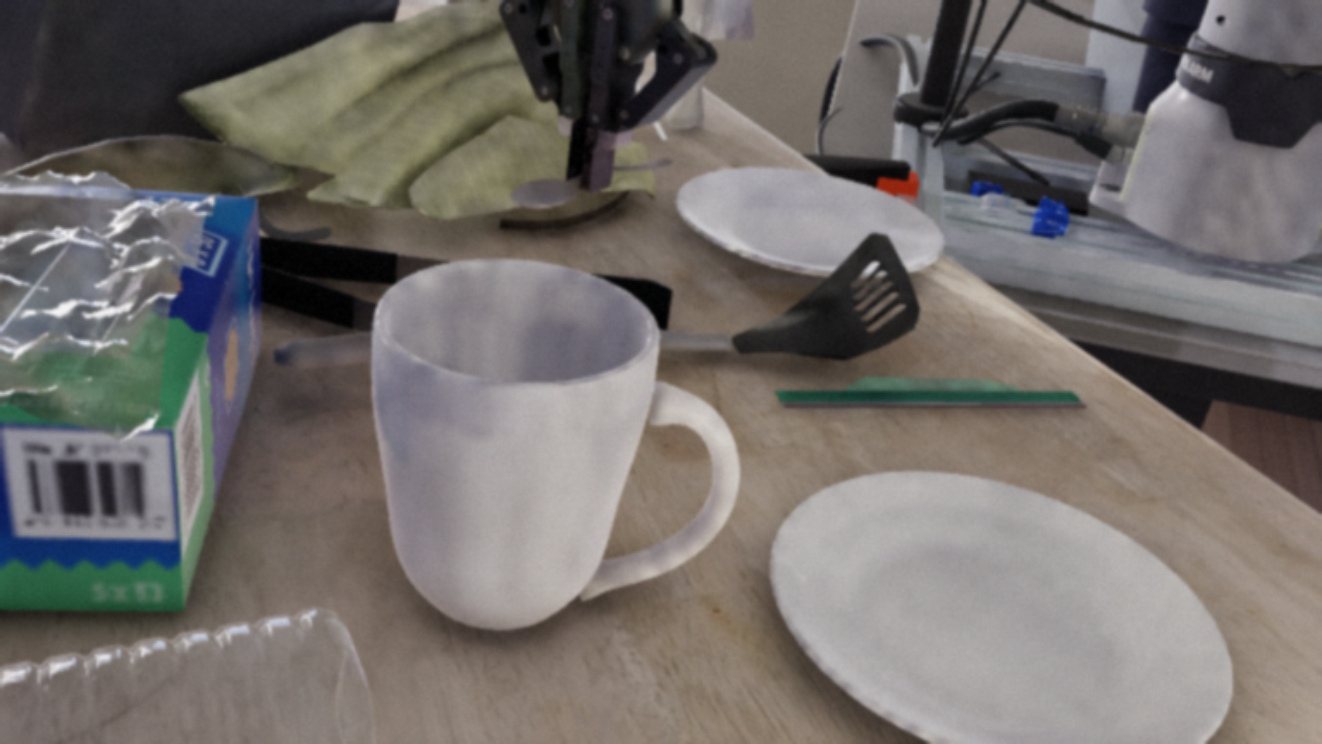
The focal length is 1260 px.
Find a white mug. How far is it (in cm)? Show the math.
Location: (522, 369)
Edge pixels: (472, 260), (602, 592)
Apparent span = sqrt((602 - 472)^2 + (592 - 260)^2) = 357 px
Real span: about 13.0 cm
Depth = focal length * real span / apparent span = 1260 * 13.0 / 357 = 45.9 cm
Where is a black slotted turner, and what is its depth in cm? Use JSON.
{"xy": [823, 328], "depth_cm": 64.9}
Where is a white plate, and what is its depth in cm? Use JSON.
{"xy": [1095, 655], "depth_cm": 47.2}
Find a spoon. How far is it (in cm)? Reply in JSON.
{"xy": [544, 188], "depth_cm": 69.2}
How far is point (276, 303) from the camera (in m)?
0.628
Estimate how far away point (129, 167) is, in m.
0.672
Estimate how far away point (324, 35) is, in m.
0.792
